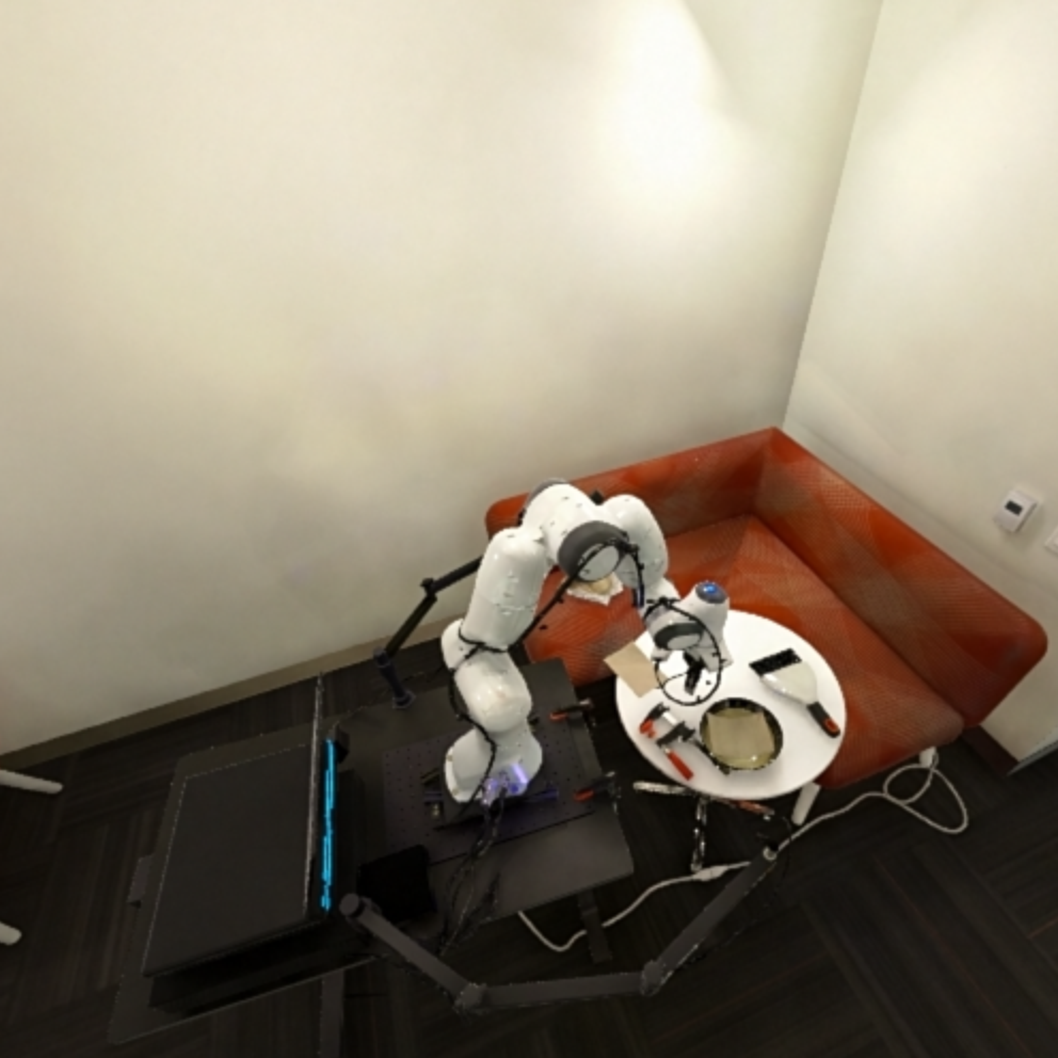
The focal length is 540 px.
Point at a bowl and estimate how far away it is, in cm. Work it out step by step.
Position in the image: (775, 730)
Endpoints: (700, 734), (782, 734)
Apparent size = 782 - 700 = 82 px
Actual size ≈ 19.8 cm
Distance = focal length · actual size / apparent size = 540 · 19.8 / 82 = 130.4 cm
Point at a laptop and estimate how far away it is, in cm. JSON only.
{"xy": [242, 871], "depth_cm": 100.8}
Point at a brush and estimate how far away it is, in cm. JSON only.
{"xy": [779, 675], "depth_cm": 147.7}
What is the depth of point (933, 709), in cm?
172.3
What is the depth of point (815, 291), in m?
2.162
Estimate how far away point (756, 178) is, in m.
1.807
